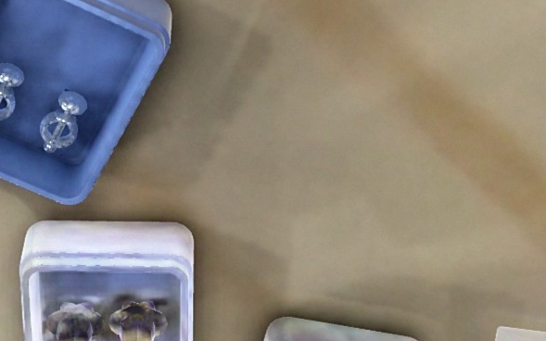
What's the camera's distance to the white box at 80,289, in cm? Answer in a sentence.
The white box at 80,289 has a depth from the camera of 17.4 cm.
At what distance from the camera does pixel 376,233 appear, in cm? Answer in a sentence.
From the lens, pixel 376,233 is about 17.4 cm away.
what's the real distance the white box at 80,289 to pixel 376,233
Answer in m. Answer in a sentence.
The distance separating the white box at 80,289 and pixel 376,233 is roughly 0.037 m.
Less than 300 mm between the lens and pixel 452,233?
yes
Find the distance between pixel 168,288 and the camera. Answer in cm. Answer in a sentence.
In camera coordinates, pixel 168,288 has a depth of 17.4 cm.
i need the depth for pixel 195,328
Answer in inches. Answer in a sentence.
Along the camera's viewing axis, pixel 195,328 is 7.1 in out.
